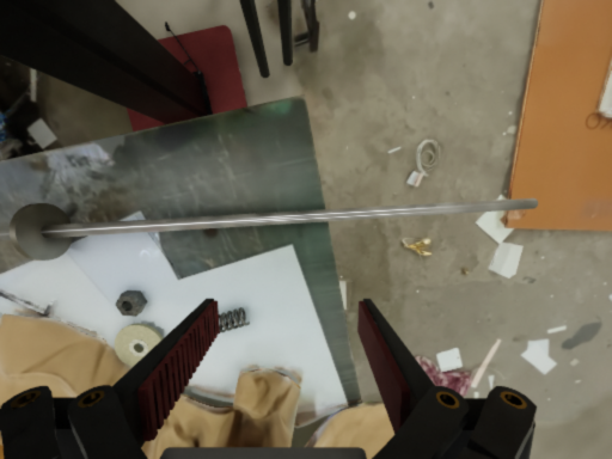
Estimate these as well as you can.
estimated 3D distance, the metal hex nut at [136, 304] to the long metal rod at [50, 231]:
12.3 cm
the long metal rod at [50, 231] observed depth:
27.8 cm
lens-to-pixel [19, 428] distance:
6.6 cm
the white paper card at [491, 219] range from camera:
106.5 cm
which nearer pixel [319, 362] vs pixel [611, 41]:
Pixel [319, 362]
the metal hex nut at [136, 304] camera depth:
31.4 cm
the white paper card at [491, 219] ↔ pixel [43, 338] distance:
137.9 cm
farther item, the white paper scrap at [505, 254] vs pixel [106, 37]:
The white paper scrap at [505, 254]
